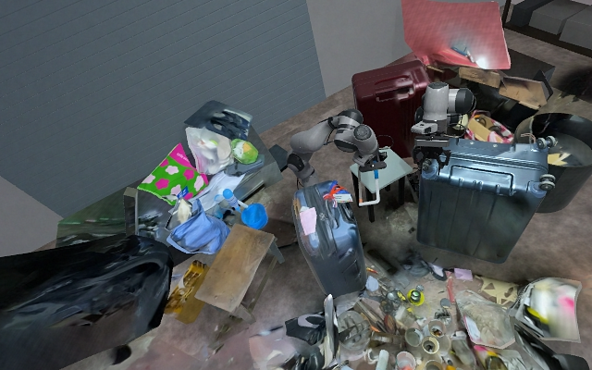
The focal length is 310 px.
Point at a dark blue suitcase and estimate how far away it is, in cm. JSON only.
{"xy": [341, 263], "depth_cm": 145.3}
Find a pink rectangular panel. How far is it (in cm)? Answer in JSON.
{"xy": [427, 36], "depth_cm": 216.2}
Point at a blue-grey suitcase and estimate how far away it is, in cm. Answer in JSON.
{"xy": [491, 177], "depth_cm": 132.2}
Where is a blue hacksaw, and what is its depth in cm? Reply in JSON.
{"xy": [376, 171], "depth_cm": 153.6}
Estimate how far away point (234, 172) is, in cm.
226.6
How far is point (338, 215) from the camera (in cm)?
146.7
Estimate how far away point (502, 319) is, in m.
1.45
